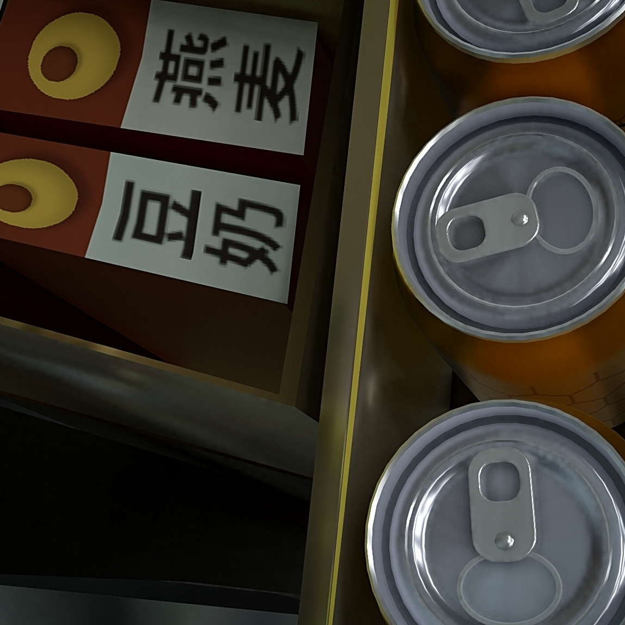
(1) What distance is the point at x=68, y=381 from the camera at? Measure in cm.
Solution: 35.6 cm
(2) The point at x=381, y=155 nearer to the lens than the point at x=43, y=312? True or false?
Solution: True
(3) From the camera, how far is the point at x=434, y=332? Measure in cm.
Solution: 23.5 cm
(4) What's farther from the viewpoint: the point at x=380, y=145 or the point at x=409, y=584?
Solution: The point at x=380, y=145
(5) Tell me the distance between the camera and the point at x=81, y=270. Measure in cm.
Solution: 32.4 cm
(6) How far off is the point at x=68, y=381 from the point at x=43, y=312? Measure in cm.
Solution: 4.0 cm
